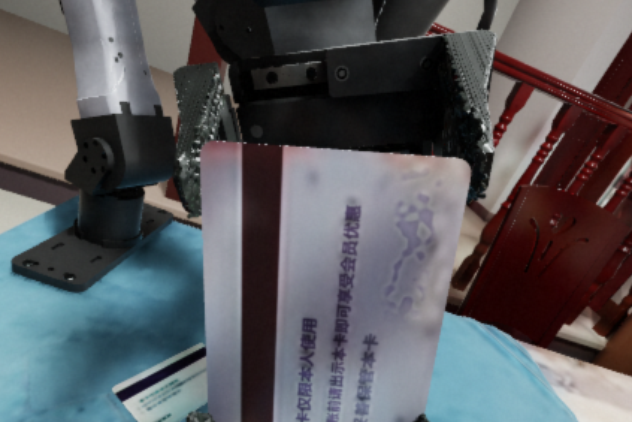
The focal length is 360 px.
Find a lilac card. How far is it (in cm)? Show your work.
Position in the image: (323, 312)
Opposite edges: (205, 308), (442, 325)
Size in pixels = √((442 − 205)² + (325 − 308)²) = 238 px
Actual size ≈ 5.4 cm
Distance from the camera = focal length × actual size / size in pixels = 360 × 5.4 / 238 = 8.2 cm
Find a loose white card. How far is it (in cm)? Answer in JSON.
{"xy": [169, 382], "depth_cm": 29.1}
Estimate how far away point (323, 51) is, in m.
0.175
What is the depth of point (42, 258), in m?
0.344
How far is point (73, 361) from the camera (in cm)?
28.0
